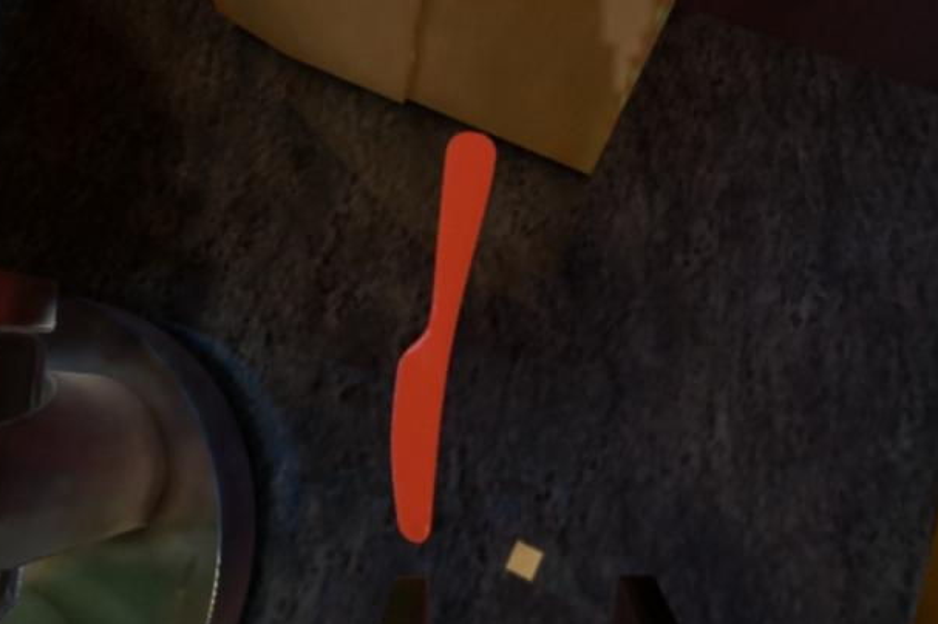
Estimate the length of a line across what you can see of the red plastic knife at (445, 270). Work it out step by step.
Physical size: about 16.9 cm
Edge pixels: (400, 528), (470, 131)
Size in the image = sqrt((470 - 400)^2 + (528 - 131)^2) = 403 px
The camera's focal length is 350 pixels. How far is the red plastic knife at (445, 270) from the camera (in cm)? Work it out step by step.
Depth = focal length * physical size / size in the image = 350 * 16.9 / 403 = 14.7 cm
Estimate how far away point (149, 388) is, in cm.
12.0
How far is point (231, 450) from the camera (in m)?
0.12
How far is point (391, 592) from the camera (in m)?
0.07
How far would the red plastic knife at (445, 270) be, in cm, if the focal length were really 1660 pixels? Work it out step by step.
Depth = focal length * physical size / size in the image = 1660 * 16.9 / 403 = 69.6 cm
